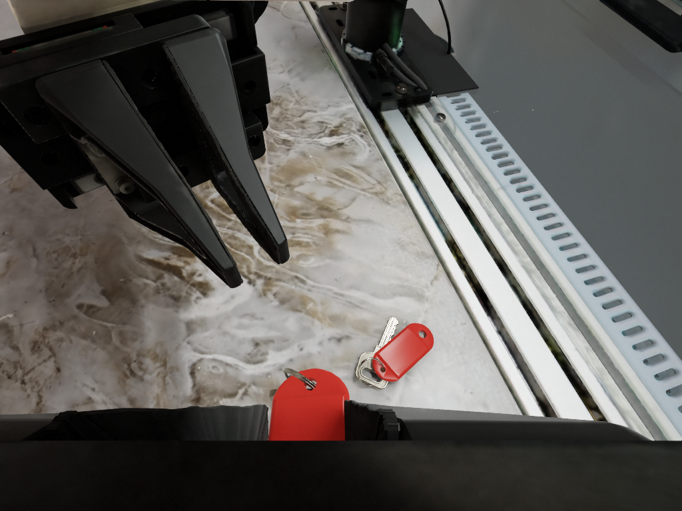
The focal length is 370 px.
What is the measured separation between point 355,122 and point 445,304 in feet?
0.682

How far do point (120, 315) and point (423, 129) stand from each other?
0.313 m

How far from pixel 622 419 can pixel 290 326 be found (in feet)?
0.731

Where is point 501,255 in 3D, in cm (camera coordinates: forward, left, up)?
(30.3, -13.0, 0.0)

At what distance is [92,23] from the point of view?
0.127m

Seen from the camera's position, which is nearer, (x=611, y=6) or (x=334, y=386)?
(x=334, y=386)

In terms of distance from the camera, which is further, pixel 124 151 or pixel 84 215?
pixel 84 215

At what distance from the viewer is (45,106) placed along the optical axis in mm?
117

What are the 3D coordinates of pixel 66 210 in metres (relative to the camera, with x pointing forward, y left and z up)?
(0.298, 0.218, 0.036)

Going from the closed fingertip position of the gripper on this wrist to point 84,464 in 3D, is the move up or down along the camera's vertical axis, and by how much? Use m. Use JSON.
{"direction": "up", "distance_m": 0.033}

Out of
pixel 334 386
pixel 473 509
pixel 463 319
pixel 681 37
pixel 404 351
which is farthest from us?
pixel 681 37

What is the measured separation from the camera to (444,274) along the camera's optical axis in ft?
0.944

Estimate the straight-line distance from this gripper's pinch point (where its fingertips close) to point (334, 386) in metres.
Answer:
0.013

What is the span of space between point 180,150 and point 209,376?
0.473 feet

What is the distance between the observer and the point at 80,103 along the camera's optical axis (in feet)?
0.362

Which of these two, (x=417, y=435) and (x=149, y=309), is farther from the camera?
(x=149, y=309)

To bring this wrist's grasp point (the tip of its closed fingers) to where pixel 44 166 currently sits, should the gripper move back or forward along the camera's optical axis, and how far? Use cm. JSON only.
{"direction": "forward", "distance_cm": 4.0}

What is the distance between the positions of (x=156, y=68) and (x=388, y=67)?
0.312 metres

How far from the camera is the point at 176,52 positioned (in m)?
0.122

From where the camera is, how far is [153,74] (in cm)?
13.2

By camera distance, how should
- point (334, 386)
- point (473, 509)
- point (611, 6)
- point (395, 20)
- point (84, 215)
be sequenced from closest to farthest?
point (473, 509) → point (334, 386) → point (84, 215) → point (395, 20) → point (611, 6)

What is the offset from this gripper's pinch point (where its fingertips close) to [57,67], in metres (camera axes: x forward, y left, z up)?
(0.014, 0.076, 0.101)

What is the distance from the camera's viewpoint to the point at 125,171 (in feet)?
0.380

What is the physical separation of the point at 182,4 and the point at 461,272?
0.788 ft

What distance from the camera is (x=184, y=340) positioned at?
0.814 ft

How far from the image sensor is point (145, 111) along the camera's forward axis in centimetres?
14.5

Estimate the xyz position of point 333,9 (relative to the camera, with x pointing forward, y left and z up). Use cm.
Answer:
(47.7, 1.0, 31.4)
